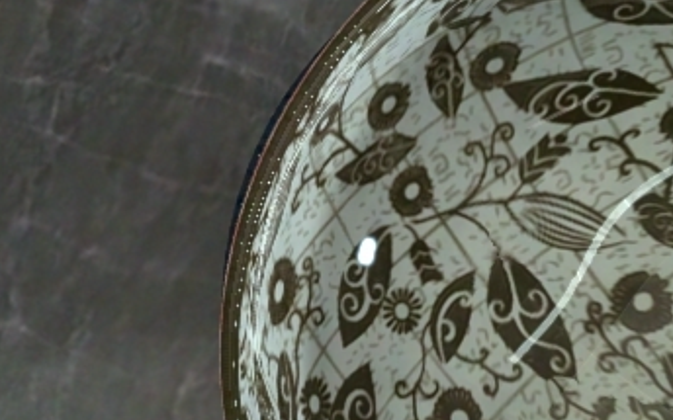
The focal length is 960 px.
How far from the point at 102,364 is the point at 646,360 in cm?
10.4

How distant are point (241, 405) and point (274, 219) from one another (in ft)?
0.105

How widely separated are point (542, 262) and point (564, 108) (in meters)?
0.028

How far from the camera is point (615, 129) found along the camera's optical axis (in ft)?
0.559

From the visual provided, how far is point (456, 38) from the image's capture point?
151 millimetres

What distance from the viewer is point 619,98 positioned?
0.549ft

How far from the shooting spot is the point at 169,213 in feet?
0.636

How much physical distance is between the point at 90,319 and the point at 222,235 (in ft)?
0.104

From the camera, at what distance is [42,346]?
19.3 cm

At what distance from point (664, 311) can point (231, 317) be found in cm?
9.8

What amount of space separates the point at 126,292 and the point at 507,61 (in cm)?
8.9

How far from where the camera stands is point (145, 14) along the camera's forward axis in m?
0.191

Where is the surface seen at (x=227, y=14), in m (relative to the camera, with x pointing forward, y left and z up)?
(0.193, 0.022, 0.039)

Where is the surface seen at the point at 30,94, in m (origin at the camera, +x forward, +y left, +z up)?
(0.190, 0.062, 0.023)

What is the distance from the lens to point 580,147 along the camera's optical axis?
17.2 centimetres

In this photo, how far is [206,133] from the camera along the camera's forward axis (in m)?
0.194

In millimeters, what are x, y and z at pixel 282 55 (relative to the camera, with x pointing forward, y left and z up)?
(194, 11, 31)

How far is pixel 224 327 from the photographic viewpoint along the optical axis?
4.37 inches
